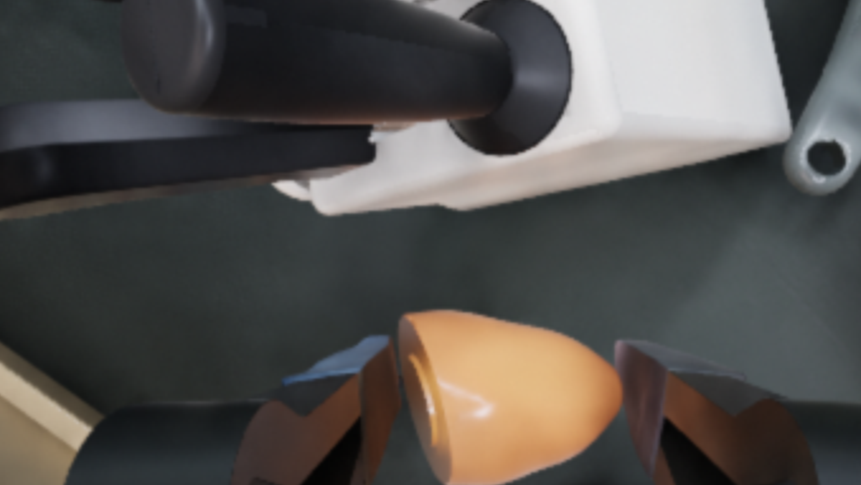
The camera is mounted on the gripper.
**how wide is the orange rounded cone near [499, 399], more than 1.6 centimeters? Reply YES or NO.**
YES.

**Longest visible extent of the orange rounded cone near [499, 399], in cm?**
4.6

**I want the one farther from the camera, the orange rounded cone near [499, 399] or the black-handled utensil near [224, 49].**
orange rounded cone

